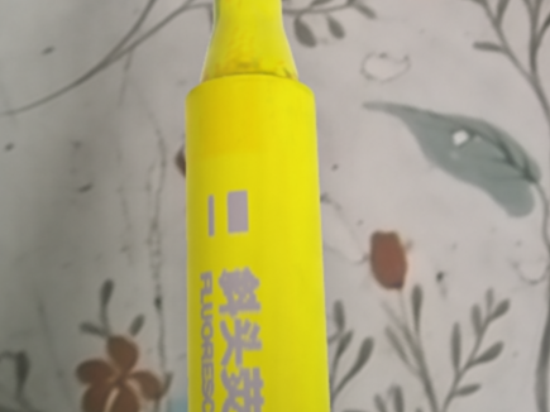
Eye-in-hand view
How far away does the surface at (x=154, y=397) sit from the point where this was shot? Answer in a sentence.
The camera's distance to the surface at (x=154, y=397) comes out to 14.1 centimeters.
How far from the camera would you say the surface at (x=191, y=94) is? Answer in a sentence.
The distance between the lens and the surface at (x=191, y=94) is 10.3 centimeters.
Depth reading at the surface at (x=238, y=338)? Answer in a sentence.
Measured from the camera, the surface at (x=238, y=338) is 9.2 centimeters away.
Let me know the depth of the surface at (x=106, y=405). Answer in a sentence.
Seen from the camera, the surface at (x=106, y=405) lies at a depth of 14.0 centimeters.
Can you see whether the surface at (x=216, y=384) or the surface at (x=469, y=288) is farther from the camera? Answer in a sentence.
Between the surface at (x=216, y=384) and the surface at (x=469, y=288), the object deeper in the scene is the surface at (x=469, y=288).
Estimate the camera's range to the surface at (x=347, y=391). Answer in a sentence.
The camera's distance to the surface at (x=347, y=391) comes out to 14.5 centimeters.
